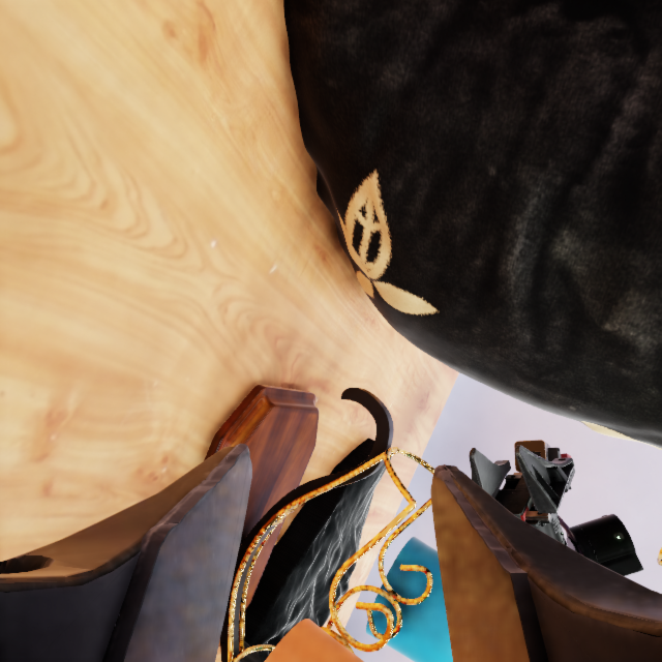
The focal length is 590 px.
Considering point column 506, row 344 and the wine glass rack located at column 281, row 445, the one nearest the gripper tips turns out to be point column 506, row 344.
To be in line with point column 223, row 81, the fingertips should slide 0.060m to the left.
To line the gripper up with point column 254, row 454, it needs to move 0.059m to the left.
